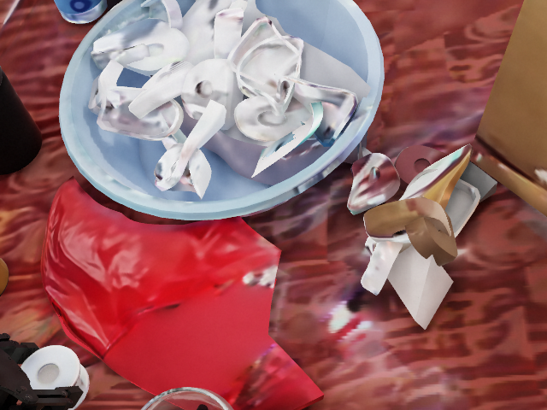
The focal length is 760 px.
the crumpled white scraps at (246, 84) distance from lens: 75.5 centimetres
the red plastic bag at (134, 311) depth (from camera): 73.1 centimetres
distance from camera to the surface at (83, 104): 82.1 centimetres
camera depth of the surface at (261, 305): 72.4 centimetres
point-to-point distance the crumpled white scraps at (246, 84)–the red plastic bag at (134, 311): 24.9 centimetres
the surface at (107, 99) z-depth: 79.7 centimetres
